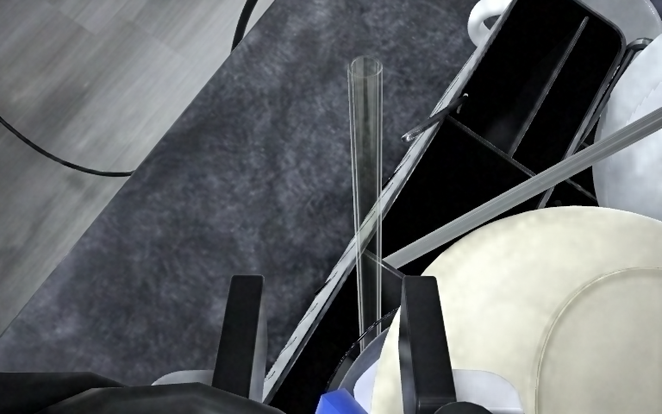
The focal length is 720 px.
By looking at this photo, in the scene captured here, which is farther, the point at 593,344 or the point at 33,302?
the point at 33,302

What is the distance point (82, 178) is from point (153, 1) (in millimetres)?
392

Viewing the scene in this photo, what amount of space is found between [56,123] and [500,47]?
43.19 inches

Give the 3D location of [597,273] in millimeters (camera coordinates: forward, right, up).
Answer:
(265, 99, -25)

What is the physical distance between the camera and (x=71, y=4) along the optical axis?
138.9 centimetres

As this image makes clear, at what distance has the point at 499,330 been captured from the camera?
0.800 ft

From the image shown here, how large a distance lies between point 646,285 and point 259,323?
7.22 inches

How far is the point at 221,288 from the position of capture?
1.423ft

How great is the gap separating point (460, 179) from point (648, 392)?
0.145 metres

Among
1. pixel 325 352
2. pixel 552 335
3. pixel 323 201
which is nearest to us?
pixel 552 335

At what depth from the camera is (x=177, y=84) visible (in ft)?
4.566

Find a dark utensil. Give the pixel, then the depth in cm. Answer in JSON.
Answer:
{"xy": [458, 113], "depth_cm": 40.2}

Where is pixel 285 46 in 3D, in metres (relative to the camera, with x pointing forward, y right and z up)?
(0.488, -0.031, 0.109)

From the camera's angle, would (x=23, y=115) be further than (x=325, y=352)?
Yes

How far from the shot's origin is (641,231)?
0.289 meters

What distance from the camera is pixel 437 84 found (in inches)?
19.93

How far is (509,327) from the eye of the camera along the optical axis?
24.5 cm

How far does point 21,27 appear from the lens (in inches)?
53.33

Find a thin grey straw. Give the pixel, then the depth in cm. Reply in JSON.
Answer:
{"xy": [521, 191], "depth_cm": 32.2}

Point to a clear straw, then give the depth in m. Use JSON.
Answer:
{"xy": [365, 216], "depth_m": 0.258}
